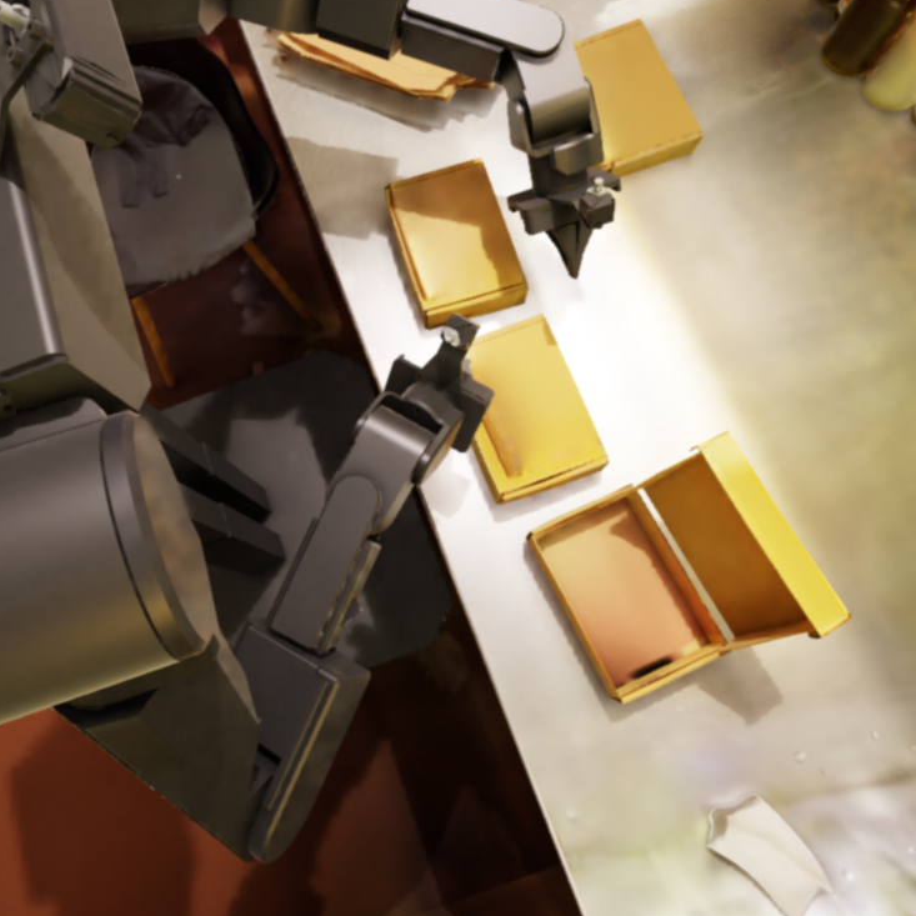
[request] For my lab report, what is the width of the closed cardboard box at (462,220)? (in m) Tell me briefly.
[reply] I'd estimate 0.132 m.
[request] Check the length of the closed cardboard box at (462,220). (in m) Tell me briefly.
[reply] About 0.192 m.
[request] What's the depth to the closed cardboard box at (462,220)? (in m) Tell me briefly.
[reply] It's about 0.847 m away.
